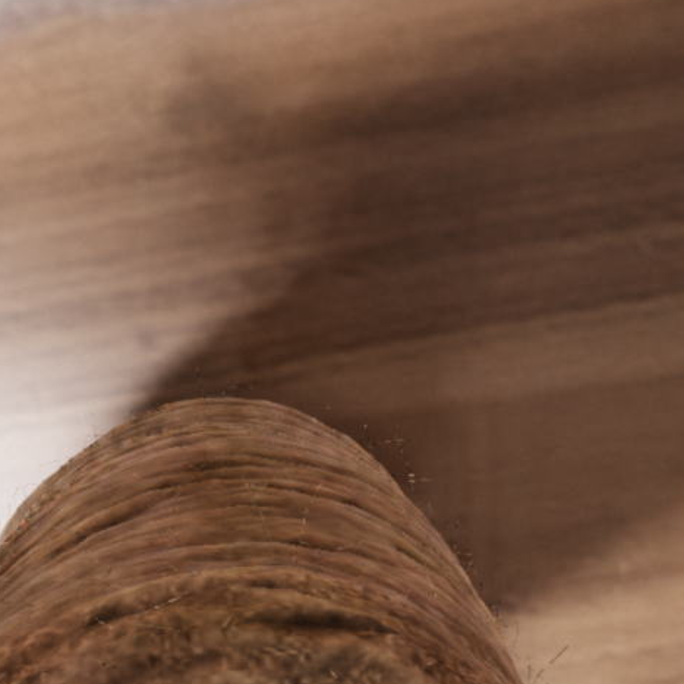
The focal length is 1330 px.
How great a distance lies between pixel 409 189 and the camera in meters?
0.222

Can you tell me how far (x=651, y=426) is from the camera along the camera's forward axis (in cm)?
23.0

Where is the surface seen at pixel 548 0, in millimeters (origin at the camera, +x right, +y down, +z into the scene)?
(33, -55, 219)

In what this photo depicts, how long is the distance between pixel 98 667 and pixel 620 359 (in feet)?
0.452

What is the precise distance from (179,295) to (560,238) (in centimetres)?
6.3

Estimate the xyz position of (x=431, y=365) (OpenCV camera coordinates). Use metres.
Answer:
(0.015, 0.004, 0.226)

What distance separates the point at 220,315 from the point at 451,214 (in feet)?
0.137

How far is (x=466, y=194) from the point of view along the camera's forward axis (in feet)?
0.730

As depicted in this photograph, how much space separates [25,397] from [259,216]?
50mm

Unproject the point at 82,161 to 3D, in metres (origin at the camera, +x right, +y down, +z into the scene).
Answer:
(-0.043, -0.030, 0.217)

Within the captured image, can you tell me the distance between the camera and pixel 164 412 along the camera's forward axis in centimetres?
19.1

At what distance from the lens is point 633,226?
0.739 ft

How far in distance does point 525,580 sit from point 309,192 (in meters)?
0.075

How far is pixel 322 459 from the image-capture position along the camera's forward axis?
0.162 m

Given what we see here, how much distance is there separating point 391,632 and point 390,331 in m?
0.114

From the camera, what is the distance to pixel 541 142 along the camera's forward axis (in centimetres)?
22.2

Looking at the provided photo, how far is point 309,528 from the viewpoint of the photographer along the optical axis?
131mm

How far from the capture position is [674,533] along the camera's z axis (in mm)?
233
